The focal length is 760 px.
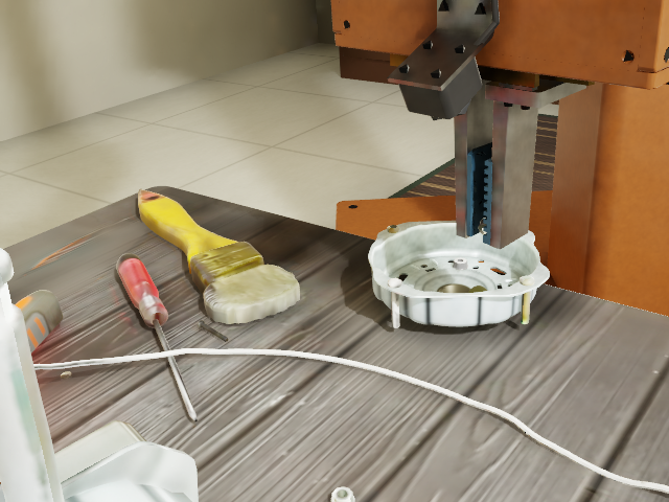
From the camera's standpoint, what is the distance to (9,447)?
0.14 m

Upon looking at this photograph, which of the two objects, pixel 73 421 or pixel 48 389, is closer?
pixel 73 421

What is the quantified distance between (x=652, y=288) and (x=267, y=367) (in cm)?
37.5

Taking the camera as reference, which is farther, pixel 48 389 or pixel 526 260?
pixel 526 260

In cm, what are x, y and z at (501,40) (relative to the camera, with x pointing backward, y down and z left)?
(-29.8, -8.2, -6.5)

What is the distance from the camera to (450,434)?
323mm

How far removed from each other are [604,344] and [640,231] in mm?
247

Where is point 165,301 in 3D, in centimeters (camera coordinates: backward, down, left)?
(-44.1, 2.9, 9.7)

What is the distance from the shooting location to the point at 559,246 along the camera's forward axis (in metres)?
0.70

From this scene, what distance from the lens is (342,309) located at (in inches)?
16.60

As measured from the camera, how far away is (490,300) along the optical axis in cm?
37.5

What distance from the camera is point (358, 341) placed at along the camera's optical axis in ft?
1.28

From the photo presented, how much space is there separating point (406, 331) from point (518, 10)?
17.5 cm

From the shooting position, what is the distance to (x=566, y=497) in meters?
0.29

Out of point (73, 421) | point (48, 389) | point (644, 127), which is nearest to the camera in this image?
point (73, 421)

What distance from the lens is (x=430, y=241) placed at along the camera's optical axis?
17.71 inches

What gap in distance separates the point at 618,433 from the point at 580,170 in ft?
1.13
